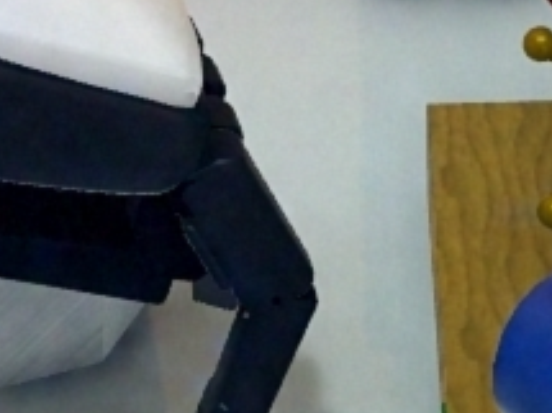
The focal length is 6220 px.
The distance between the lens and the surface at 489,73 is 1.64 m.
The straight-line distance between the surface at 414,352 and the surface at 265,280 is 0.17 m.
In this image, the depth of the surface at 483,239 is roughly 1.53 m.
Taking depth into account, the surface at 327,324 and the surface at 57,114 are 0.22 m apart.
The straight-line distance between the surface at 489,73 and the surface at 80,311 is 0.16 m.
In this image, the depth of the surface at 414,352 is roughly 1.55 m.
